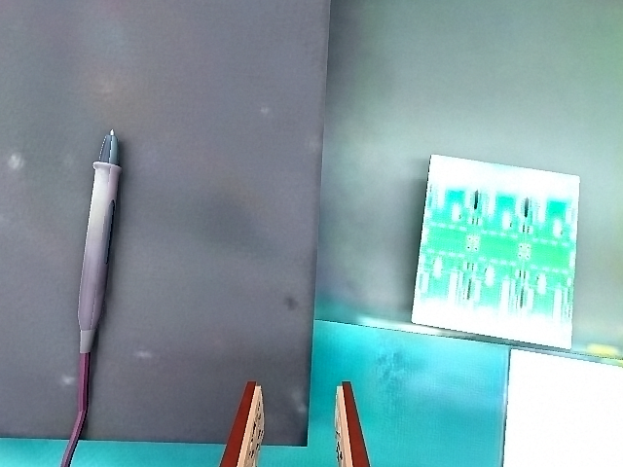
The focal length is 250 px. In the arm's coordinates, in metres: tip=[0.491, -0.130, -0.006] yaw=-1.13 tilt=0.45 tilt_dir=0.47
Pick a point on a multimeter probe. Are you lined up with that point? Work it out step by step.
Multimeter probe: at (87, 320)
Spot straight below the gripper: (303, 363)
Error right in the image ≈ -0.124 m
Error up in the image ≈ 0.026 m
Image right, in the arm's axes = (cos(yaw), sin(yaw)) = (cos(-1.13), sin(-1.13)) = (0.427, -0.904)
Image up, in the arm's axes = (-sin(yaw), cos(yaw)) = (0.904, 0.427)
Move = error right × image right + error up × image up = -0.124 × (0.427, -0.904) + 0.026 × (0.904, 0.427) = (-0.029, 0.123) m
Target = tip + move = (0.491, -0.130) + (-0.029, 0.123) = (0.462, -0.007) m
Length of the move = √((-0.029)² + 0.123²) = 0.126 m
Lined up (within 0.02 m)? 0.126 ≥ 0.02, so no
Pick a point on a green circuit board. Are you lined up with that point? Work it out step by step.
Green circuit board: at (515, 277)
Spot straight below the gripper: (303, 363)
Error right in the image ≈ 0.177 m
Error up in the image ≈ 0.046 m
Image right, in the arm's axes = (cos(yaw), sin(yaw)) = (cos(-1.13), sin(-1.13)) = (0.427, -0.904)
Image up, in the arm's axes = (-sin(yaw), cos(yaw)) = (0.904, 0.427)
Move = error right × image right + error up × image up = 0.177 × (0.427, -0.904) + 0.046 × (0.904, 0.427) = (0.117, -0.140) m
Target = tip + move = (0.491, -0.130) + (0.117, -0.140) = (0.608, -0.270) m
Length of the move = √(0.117² + (-0.140)²) = 0.182 m
Lined up (within 0.02 m)? 0.182 ≥ 0.02, so no
